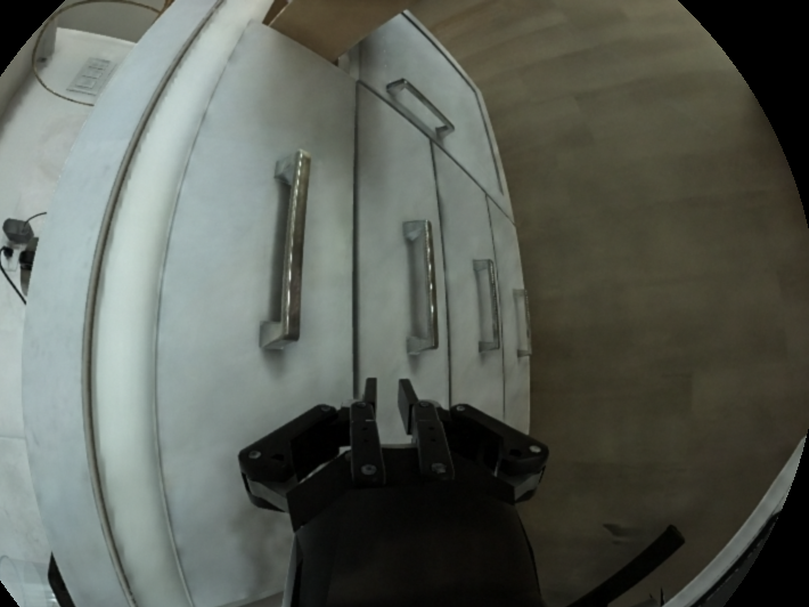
### Along the gripper's forward direction, how far do the fingertips have left to point (x=327, y=127)?
A) 67 mm
B) 112 mm
B)

### Report the depth value at point (x=353, y=147).
A) 559 mm
B) 1091 mm
C) 286 mm
D) 147 mm
C)

### distance from fingertips to point (x=242, y=223)?
A) 258 mm
B) 92 mm
C) 55 mm
D) 154 mm
D)

### In the photo, does point (x=327, y=127) appear to the left of the hand?
A) No
B) Yes
B)

### Where does point (x=353, y=147) sit laterally compared with the fingertips?
A) 29 mm to the right
B) 29 mm to the left
B)

